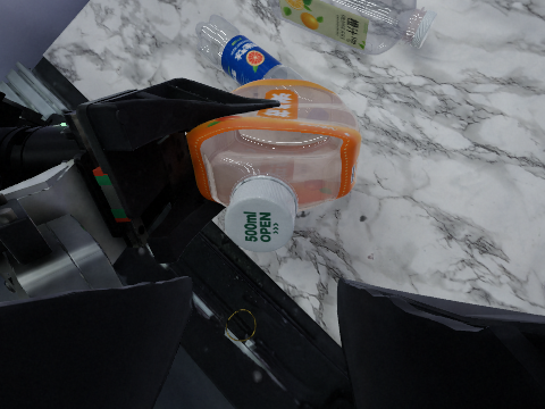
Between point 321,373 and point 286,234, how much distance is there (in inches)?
11.28

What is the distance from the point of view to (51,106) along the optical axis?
1.743 ft

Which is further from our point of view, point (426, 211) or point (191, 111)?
point (426, 211)

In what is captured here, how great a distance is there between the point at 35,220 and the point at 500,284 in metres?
0.407

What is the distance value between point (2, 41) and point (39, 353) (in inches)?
29.24

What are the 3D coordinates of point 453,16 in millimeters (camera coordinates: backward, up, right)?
(-348, 261, 254)

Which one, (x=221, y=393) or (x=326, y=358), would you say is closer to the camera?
(x=326, y=358)

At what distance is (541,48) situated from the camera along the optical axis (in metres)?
0.311

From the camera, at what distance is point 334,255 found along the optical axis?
1.112ft

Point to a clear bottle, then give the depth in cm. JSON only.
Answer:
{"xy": [325, 157], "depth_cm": 13.6}

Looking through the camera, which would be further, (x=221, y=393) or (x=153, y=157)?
(x=221, y=393)

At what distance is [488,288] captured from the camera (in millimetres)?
286

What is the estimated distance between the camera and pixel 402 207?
1.068 ft

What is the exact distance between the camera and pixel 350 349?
7.3cm

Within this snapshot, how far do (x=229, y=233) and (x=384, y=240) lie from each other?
0.877 feet

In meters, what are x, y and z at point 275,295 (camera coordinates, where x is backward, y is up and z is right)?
(-0.365, -0.126, 0.006)

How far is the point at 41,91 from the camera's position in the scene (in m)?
0.547

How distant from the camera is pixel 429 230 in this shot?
0.313 metres
